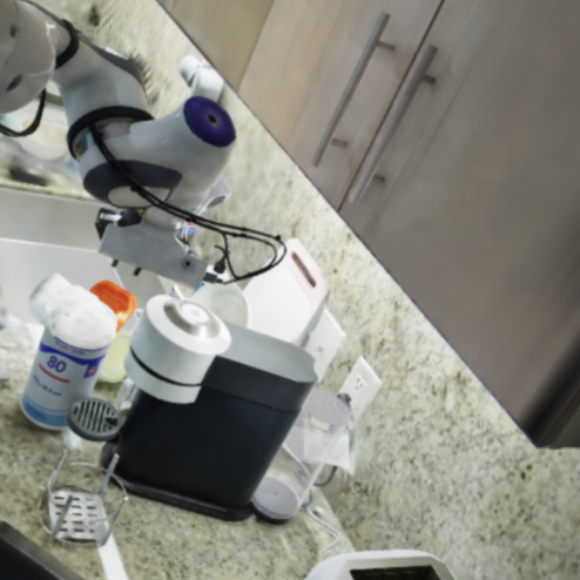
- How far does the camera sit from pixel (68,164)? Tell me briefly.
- Roughly 2.27 metres.
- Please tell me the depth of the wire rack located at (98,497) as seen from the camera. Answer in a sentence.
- It's about 1.32 metres away.
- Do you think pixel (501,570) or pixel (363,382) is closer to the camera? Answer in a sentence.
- It's pixel (501,570).
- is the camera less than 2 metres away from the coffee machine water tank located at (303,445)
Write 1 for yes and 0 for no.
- 1
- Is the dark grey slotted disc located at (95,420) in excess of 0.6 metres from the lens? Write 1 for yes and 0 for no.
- 1
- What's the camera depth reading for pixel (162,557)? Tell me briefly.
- Depth: 1.30 metres.
